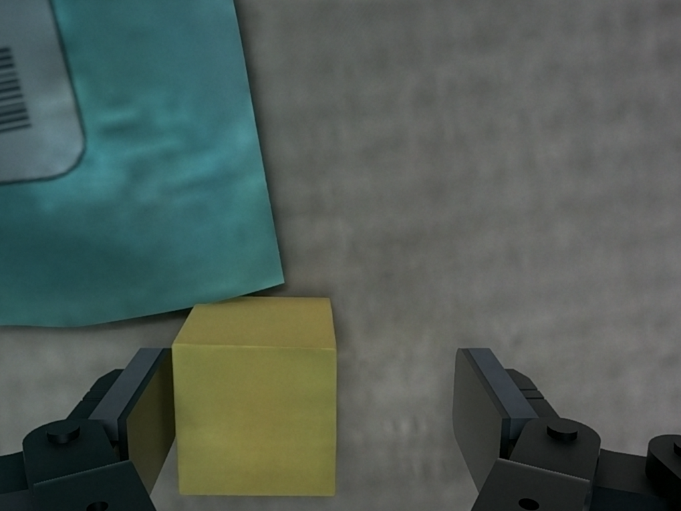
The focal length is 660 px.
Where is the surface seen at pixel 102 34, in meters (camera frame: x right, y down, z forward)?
(-0.049, -0.046, 0.137)

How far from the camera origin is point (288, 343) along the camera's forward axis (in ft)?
0.454

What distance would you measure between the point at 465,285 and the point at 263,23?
0.271 ft

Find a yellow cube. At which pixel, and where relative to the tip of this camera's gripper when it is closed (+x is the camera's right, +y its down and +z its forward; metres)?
[225,348], offset (-0.018, -0.011, -0.016)

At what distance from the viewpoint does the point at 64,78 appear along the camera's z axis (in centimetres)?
13.5

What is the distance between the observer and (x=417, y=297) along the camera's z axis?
173 mm

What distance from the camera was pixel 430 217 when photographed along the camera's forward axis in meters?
0.168

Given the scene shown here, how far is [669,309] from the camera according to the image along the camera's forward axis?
0.177 metres

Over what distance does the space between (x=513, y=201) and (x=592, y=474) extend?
0.086 meters

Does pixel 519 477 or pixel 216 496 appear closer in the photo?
pixel 519 477

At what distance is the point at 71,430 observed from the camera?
0.104 meters

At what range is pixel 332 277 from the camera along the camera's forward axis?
17.1cm

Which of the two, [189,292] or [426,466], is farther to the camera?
[426,466]

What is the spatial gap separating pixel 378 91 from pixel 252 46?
0.032m

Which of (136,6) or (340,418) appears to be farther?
(340,418)

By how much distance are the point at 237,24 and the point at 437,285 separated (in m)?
0.081

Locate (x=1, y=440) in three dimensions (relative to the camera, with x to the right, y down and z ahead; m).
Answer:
(-0.091, 0.050, 0.177)

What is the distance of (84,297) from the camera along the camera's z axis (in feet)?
0.528
